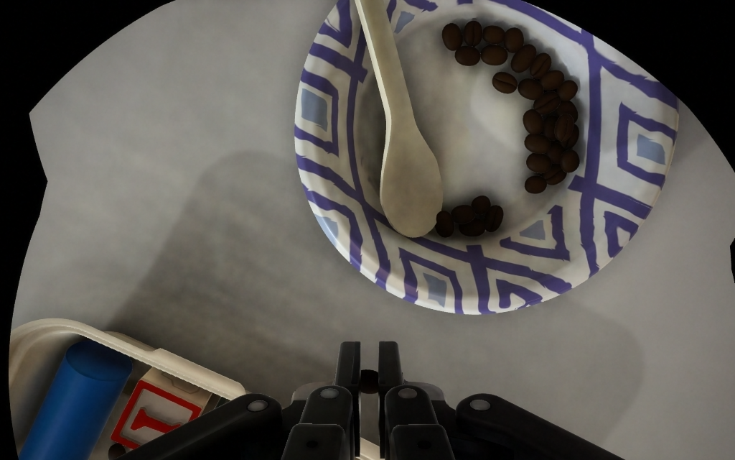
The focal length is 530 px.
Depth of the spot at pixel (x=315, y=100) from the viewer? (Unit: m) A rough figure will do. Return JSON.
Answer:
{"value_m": 0.20}
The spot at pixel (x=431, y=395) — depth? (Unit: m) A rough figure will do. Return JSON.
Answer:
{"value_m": 0.15}
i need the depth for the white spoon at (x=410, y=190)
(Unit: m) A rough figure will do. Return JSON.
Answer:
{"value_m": 0.24}
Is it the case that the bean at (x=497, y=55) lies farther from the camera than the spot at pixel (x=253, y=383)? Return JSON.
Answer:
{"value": false}
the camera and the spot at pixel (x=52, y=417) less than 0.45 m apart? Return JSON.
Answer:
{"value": true}
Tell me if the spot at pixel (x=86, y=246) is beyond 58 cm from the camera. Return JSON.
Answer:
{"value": false}
